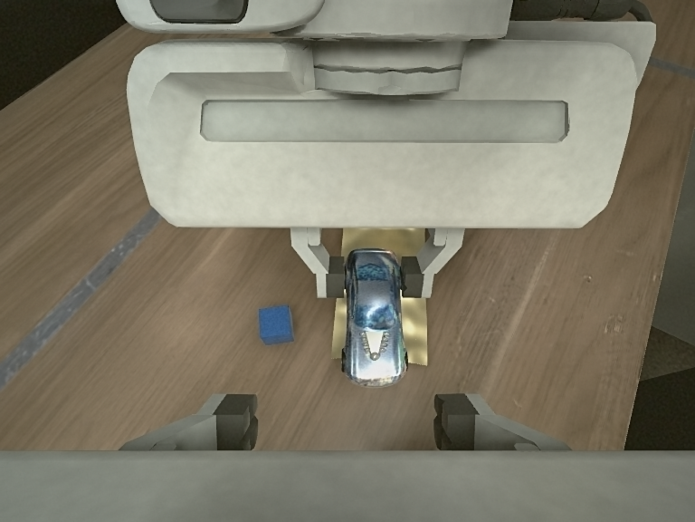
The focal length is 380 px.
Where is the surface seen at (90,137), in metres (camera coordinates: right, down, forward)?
(-0.299, -0.143, 0.438)

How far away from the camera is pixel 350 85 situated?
0.128m

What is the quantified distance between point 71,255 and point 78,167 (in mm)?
114

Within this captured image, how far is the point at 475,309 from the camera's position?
1.124 feet

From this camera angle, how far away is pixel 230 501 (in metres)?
0.065

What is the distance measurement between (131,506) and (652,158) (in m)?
0.549

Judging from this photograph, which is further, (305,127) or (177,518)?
(305,127)

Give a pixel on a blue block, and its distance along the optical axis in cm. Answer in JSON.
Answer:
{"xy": [280, 333], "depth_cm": 30.6}

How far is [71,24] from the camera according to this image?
49.7 centimetres

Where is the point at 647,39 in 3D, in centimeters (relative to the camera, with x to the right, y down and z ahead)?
(11.4, -8.4, 14.3)

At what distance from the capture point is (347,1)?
10.5 cm

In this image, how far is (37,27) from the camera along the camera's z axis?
46.8 cm

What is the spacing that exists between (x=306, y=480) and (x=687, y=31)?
0.770 m

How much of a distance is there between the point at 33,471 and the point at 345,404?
0.251 m

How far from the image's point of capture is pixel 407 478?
70mm

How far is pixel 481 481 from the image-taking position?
0.070 metres

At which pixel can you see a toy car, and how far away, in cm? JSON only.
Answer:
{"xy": [366, 297], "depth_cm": 19.5}

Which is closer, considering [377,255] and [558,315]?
[377,255]

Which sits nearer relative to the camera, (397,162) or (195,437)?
(195,437)
